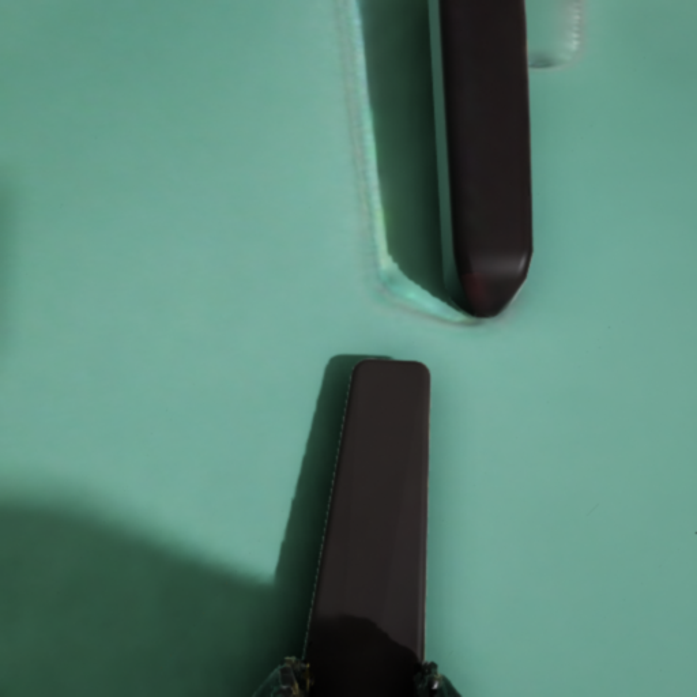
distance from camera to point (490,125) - 12.4cm
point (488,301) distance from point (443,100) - 4.4cm
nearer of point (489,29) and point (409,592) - point (409,592)
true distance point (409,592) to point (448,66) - 10.3cm
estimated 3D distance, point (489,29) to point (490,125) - 2.5cm
